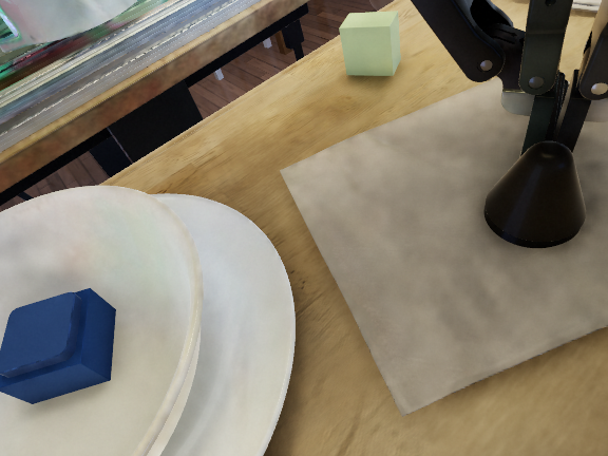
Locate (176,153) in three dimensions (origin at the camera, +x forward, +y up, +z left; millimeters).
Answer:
(263, 47, 81)

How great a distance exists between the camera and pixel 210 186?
0.768ft

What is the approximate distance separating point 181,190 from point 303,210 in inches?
3.13

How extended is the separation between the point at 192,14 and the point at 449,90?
1.159ft

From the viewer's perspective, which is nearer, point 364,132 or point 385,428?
point 385,428

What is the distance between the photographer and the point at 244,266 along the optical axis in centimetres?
16.9

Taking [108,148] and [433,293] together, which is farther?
[108,148]

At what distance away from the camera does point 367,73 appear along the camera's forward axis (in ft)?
0.883

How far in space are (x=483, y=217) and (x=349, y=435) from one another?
103 millimetres

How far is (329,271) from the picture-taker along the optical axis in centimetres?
17.8

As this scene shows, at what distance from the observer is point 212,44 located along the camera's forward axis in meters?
0.493

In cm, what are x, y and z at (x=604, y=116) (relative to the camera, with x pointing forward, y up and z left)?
(15.1, 4.1, -11.1)

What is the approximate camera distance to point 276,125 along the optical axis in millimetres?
259

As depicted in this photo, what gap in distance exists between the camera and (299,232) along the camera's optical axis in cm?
19.6

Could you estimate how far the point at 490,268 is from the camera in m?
0.158

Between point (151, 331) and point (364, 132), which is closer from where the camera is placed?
point (151, 331)
